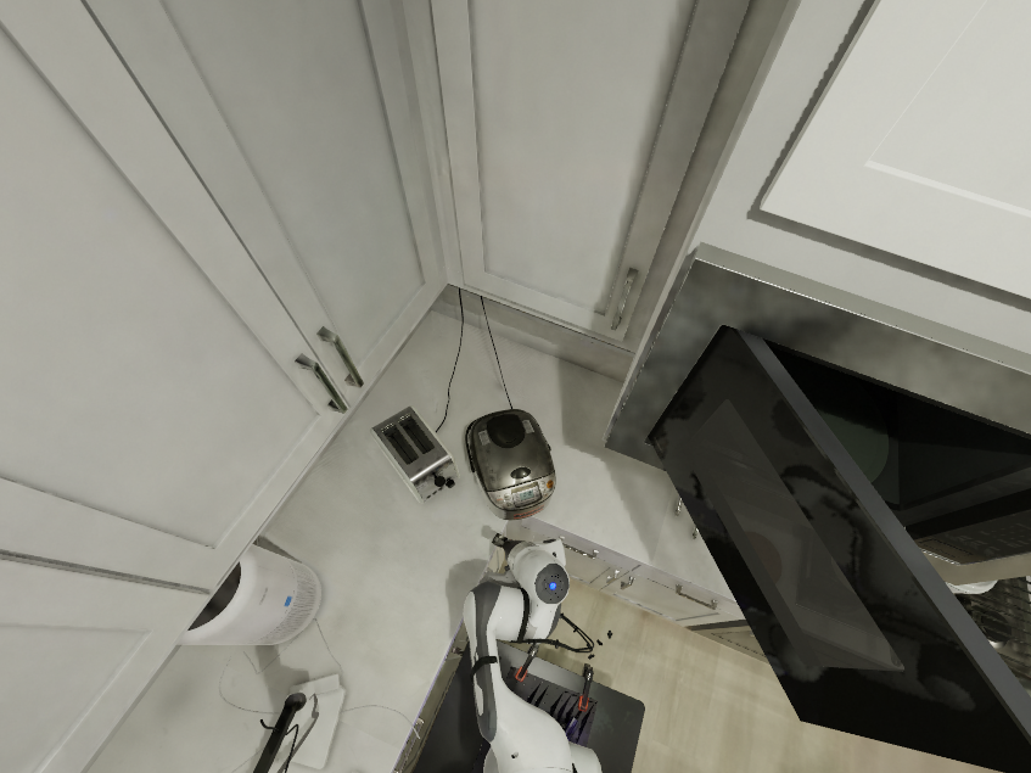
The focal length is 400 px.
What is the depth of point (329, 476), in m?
1.31
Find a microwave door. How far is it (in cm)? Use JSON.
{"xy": [827, 619], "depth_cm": 49.8}
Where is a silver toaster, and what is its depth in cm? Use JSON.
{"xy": [393, 437], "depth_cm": 125.8}
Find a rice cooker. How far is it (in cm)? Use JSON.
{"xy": [509, 447], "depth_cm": 118.2}
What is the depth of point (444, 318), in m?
1.65
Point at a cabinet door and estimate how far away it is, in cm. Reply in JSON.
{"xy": [279, 125], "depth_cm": 49.2}
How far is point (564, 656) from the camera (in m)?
1.99
